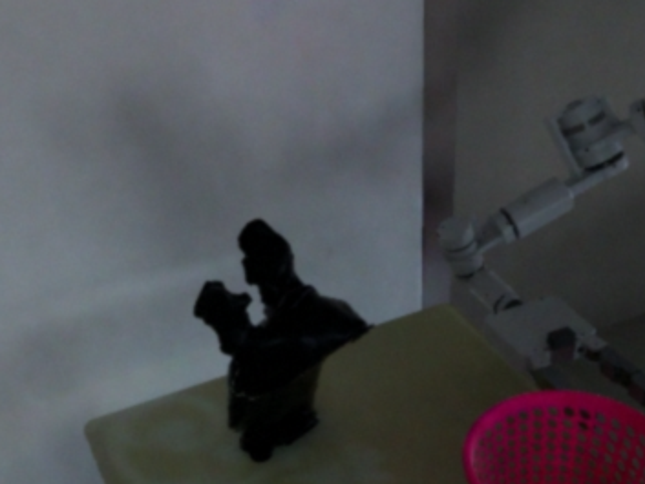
Is it the case that the spot at <326, 353> is closer to the camera than the spot at <99, 424>? Yes.
Compared with the tied black bag at pixel <267, 366>, is the spot at <454, 139> farther from the camera? Yes.
Which is nearer in depth, the spot at <329, 466> or the spot at <623, 220>? The spot at <329, 466>.
From the viewpoint of this shot, is the spot at <384, 453> under 100 cm away? No.
Quick one: depth of the spot at <421, 472>? 161 cm.
